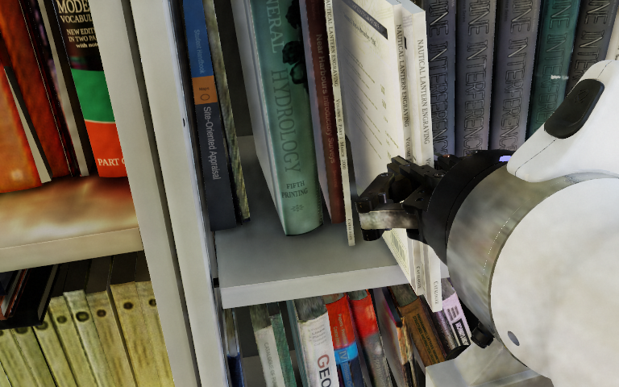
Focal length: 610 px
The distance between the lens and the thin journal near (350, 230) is 57.3 cm.
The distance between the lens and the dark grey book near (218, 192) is 58.6 cm.
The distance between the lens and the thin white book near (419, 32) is 37.7 cm.
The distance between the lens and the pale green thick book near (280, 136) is 53.9 cm.
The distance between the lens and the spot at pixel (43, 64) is 52.5 cm.
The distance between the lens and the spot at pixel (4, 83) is 51.6 cm.
